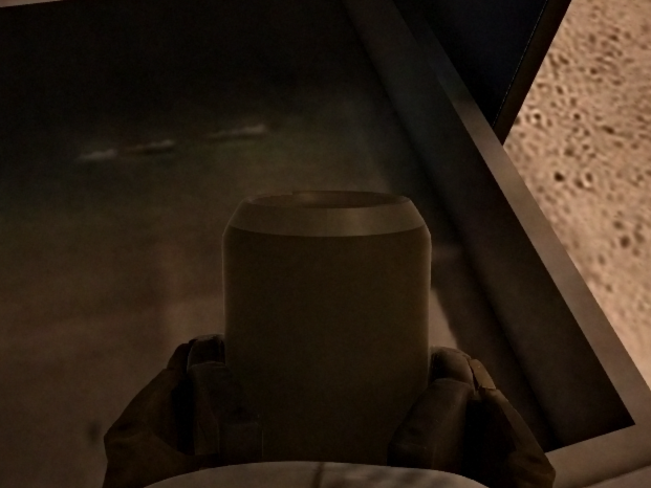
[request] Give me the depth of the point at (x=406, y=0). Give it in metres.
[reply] 0.46 m
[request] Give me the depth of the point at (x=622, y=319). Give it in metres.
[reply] 0.57 m
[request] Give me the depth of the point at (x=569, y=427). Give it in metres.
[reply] 0.33 m
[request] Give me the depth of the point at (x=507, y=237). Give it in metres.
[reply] 0.36 m
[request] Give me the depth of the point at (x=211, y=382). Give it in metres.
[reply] 0.14 m
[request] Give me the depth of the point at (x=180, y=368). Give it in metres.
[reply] 0.16 m
